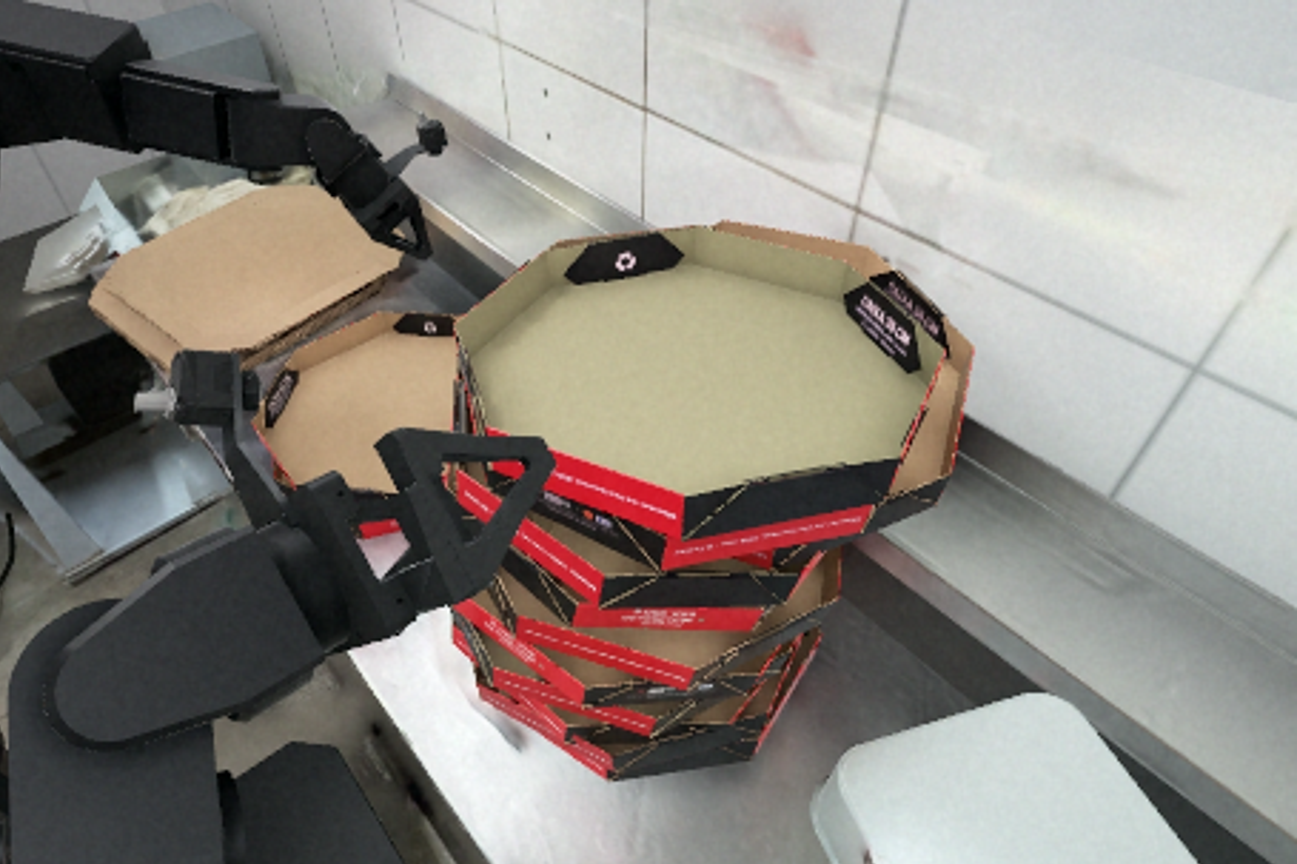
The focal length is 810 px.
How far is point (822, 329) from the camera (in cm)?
70.0
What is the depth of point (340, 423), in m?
1.120
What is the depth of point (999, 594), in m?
0.741
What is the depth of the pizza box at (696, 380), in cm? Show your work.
Actual size ≈ 36.2 cm
Endpoints: (473, 418), (934, 341)
Size in pixels = √((934 - 473)² + (418 - 341)²) = 467 px
Distance = focal length × actual size / size in pixels = 810 × 36.2 / 467 = 62.8 cm
